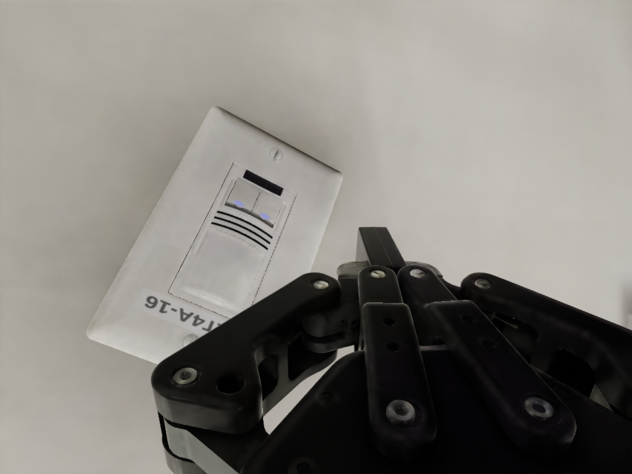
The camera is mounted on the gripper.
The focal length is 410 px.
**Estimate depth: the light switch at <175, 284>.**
6.7 inches

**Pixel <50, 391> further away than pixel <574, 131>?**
nope

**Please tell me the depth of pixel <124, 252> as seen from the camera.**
6.8 inches

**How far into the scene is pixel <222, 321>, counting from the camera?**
6.8 inches

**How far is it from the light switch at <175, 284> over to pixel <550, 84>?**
12.5 inches

